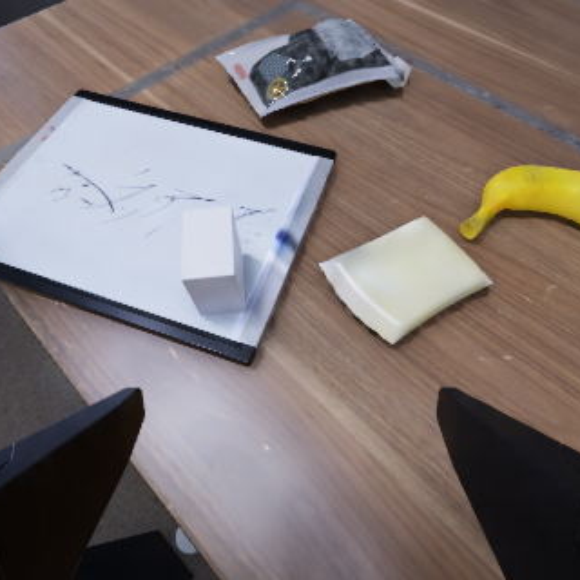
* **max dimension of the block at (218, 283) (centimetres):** 7
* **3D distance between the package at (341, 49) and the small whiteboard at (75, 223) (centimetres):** 29
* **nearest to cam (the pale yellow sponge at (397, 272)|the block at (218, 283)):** block
